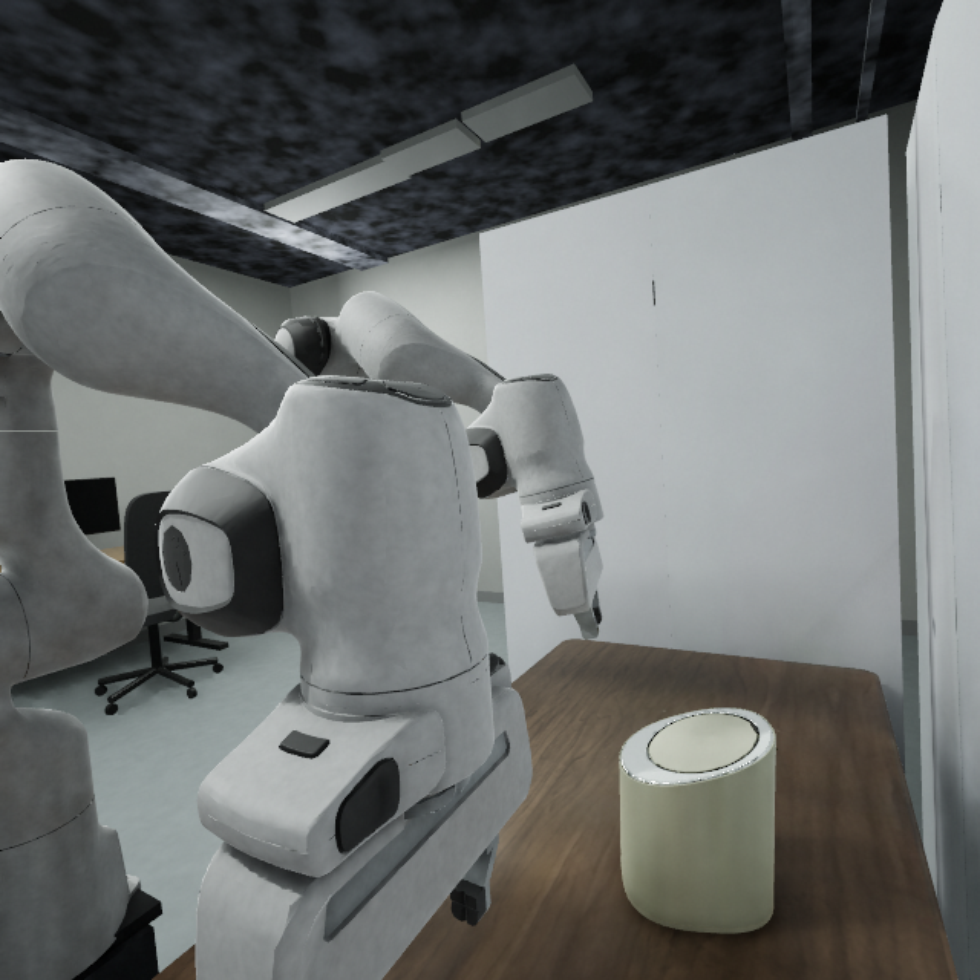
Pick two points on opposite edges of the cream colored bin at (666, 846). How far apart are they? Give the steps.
True size ≈ 13.5 cm
Edge pixels: (620, 817), (774, 822)
Apparent size = √((774 - 620)² + (822 - 817)²) = 154 px
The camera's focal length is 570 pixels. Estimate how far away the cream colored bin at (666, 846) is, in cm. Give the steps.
Distance from the camera = focal length · true size / apparent size = 570 · 13.5 / 154 = 50.0 cm
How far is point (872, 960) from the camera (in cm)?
46.0
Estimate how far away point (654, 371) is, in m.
1.17
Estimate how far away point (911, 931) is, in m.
0.48
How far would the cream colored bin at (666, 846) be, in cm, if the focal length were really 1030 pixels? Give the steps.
Distance from the camera = focal length · true size / apparent size = 1030 · 13.5 / 154 = 90.3 cm
